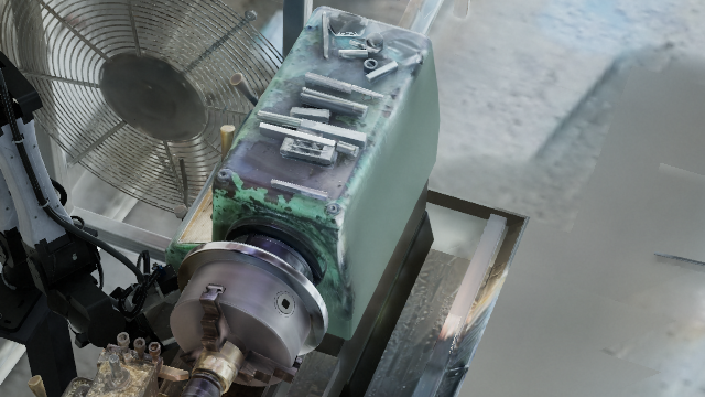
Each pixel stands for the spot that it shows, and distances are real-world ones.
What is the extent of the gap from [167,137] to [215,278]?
107.4 cm

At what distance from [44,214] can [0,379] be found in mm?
1310

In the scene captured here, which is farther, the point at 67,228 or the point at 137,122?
the point at 137,122

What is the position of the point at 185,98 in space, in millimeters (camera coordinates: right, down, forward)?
(-312, -186, 2888)

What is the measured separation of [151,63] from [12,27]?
295mm

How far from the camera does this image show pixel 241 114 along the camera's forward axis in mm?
2864

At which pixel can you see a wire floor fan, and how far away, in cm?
(160, 99), 291.6 cm

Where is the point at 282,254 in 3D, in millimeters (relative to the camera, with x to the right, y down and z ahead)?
(-91, 72, 2007)

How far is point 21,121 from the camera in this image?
1988mm

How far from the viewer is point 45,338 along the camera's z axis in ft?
7.80

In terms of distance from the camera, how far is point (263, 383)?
6.622ft

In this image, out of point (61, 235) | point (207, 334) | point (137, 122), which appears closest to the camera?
point (207, 334)

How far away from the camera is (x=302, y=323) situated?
6.483ft

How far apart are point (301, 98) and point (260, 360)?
1.206 feet

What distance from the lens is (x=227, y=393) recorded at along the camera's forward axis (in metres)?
2.12

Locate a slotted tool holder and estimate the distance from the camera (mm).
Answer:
[312, 151], 2037 mm

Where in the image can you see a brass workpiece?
[212, 362]

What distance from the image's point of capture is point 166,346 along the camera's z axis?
7.410ft

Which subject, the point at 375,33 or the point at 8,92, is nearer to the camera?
the point at 8,92

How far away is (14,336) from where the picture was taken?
7.317 ft
